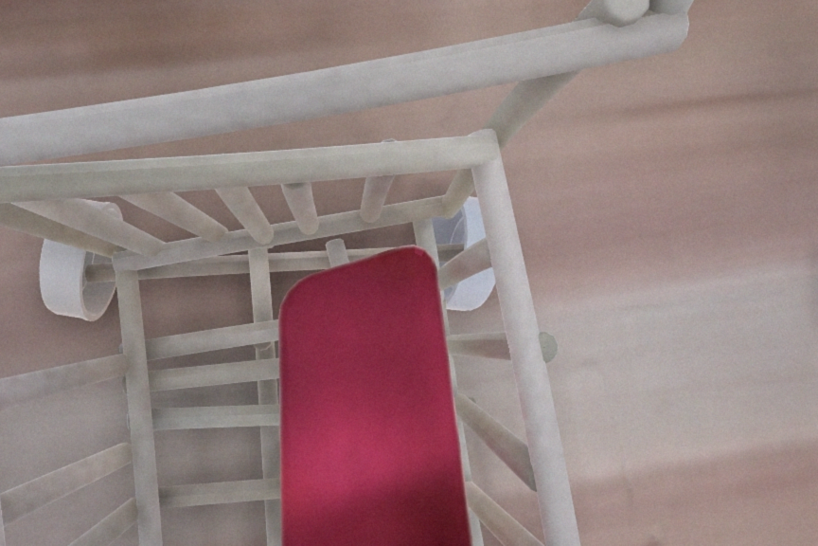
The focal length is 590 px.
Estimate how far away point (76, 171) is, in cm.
7.9
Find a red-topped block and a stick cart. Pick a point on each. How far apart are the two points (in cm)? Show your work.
Red-topped block: at (333, 375), depth ≈ 10.2 cm
Stick cart: at (466, 237), depth ≈ 14.8 cm
Gap in the image plane ≈ 4.2 cm
Depth gap = 14.8 − 10.2 = 4.6 cm
Distance = √(gap in the image plane² + depth gap²) = √(4.2² + 4.6²) = 6.2 cm
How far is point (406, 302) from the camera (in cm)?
10.4
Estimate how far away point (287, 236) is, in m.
0.138
